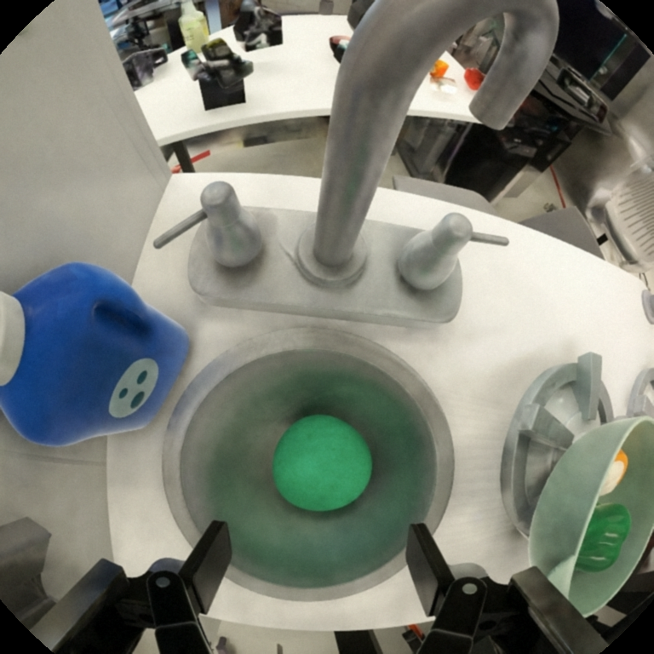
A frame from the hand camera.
Find the depth of the tap knob near (421, 267).
Options: 2.6 cm | 13.1 cm | 7.7 cm | 4.5 cm
13.1 cm
What's the camera depth reading for point (60, 199)?
Options: 12.3 cm | 8.1 cm | 18.7 cm
8.1 cm
Find the distance between the blue detergent bottle near (80, 338) and the camera.
Options: 3.3 cm | 1.7 cm | 6.3 cm
6.3 cm
Could you estimate how far the green ball near (340, 464) is from the camera?
Options: 14.9 cm | 6.7 cm | 10.0 cm | 22.4 cm
14.9 cm
I need the actual distance from the blue detergent bottle near (80, 338) to the tap knob near (421, 267), not the on-screen one.
Options: 30.0 cm | 13.7 cm
13.7 cm
What's farther from the viewpoint: the tap spout near (391, 65) or point (109, 125)?
Options: the tap spout near (391, 65) | point (109, 125)
point (109, 125)
